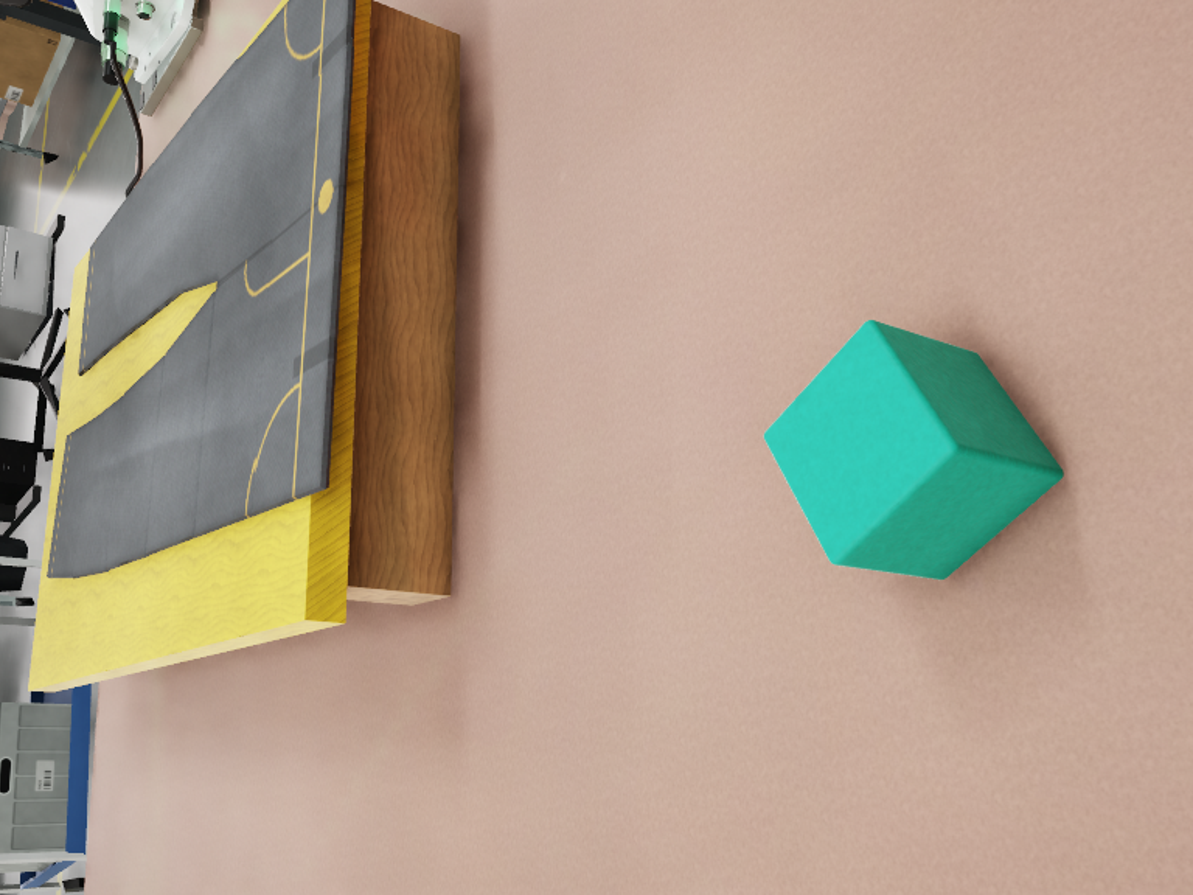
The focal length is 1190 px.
Give me the width of the green cube, please. Answer in inches.

2.8

Camera distance of the green cube, in inches?

12.0

